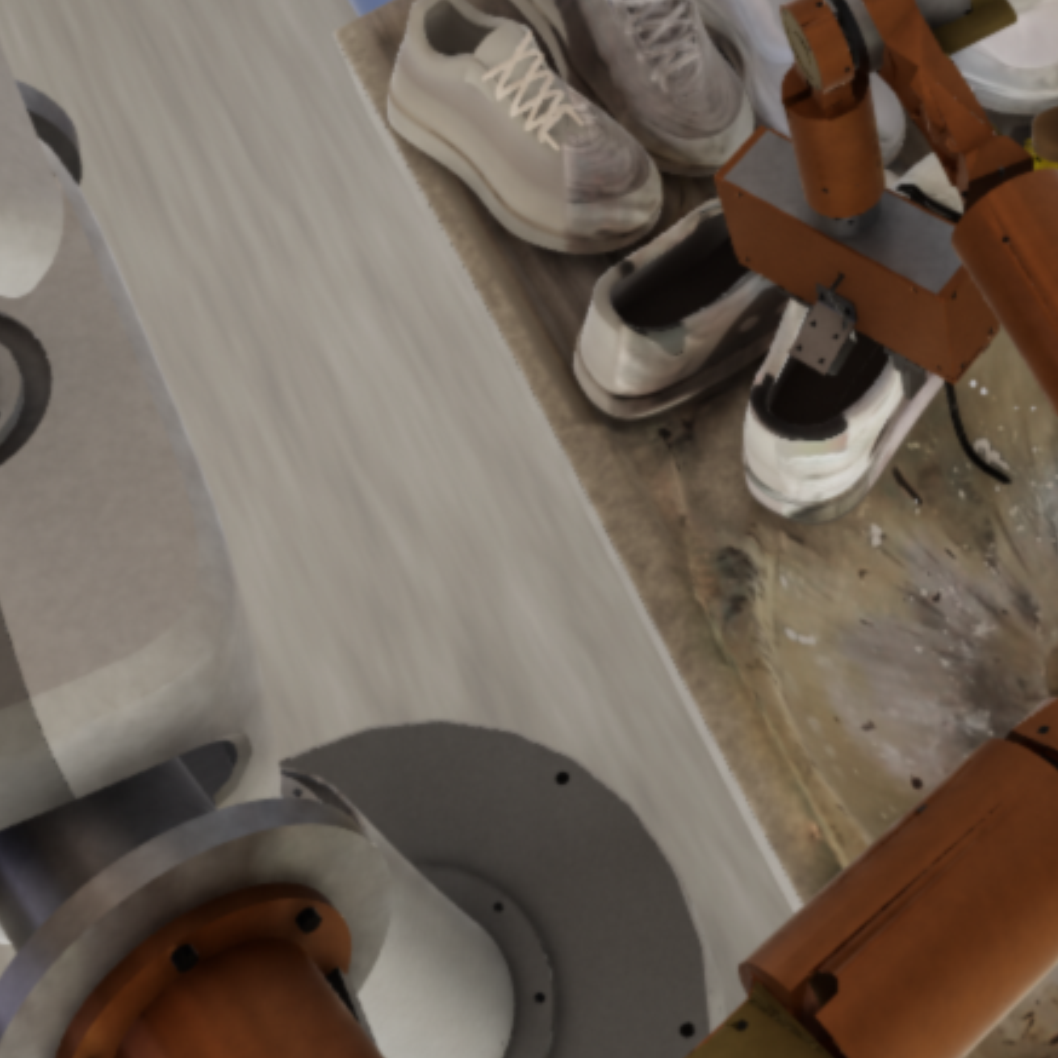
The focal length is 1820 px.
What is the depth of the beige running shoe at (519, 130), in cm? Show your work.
Real size ≈ 21.8 cm
Opposite edges: (406, 30), (640, 236)
Size in the image = √((640 - 406)² + (236 - 30)²) = 312 px
Depth = focal length × real size / size in the image = 1820 × 21.8 / 312 = 127.2 cm
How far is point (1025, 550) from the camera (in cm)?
128.0
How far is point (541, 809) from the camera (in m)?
1.64
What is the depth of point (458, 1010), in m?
1.40
